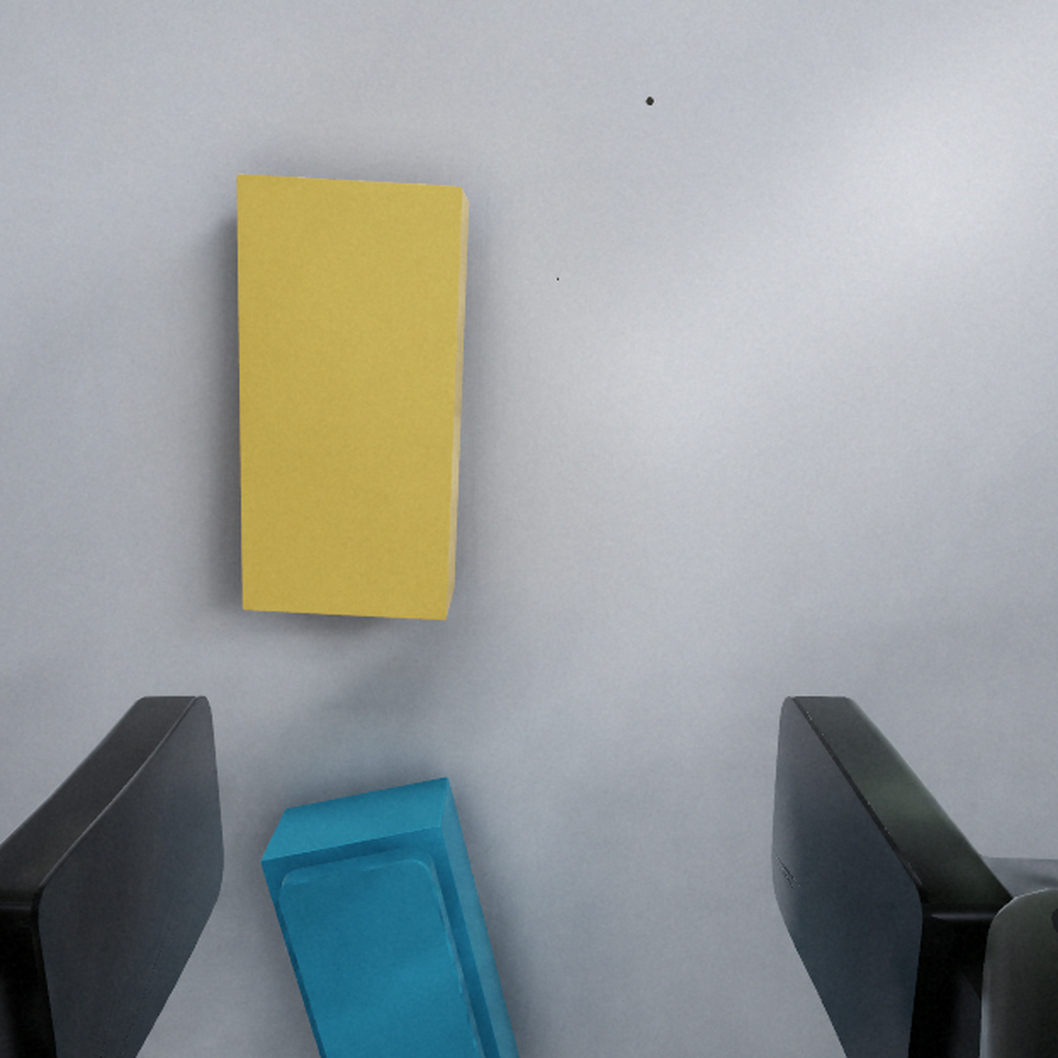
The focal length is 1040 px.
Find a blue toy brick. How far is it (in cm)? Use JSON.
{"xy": [401, 967], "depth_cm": 17.7}
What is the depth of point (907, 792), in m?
0.08
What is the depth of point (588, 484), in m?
0.18
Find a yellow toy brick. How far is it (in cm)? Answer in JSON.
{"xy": [382, 539], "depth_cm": 15.9}
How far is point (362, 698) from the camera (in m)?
0.19
